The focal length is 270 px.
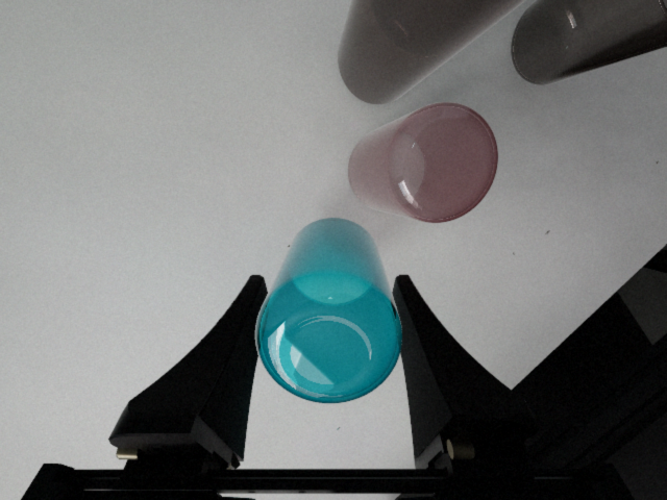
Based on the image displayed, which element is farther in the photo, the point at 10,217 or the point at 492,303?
the point at 492,303

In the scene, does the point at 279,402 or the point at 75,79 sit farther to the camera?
the point at 279,402

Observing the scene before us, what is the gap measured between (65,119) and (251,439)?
1.077 ft

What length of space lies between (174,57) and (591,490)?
301mm

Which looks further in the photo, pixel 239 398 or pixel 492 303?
pixel 492 303

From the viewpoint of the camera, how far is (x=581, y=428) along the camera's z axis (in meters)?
0.326

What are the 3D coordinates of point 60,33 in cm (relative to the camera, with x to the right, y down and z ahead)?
(-18.5, -14.7, 18.5)

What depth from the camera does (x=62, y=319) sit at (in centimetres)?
23.2

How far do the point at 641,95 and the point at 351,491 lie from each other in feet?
1.268

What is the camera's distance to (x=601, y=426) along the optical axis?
0.311m

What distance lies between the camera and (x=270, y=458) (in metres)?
0.299

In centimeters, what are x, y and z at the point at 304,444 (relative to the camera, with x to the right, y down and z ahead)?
(-3.2, 21.5, 30.0)

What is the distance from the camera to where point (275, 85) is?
0.209 metres

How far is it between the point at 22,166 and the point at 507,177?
39.4cm

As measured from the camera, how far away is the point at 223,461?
0.299ft

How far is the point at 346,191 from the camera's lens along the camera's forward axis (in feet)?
0.773

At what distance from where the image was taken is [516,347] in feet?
0.994
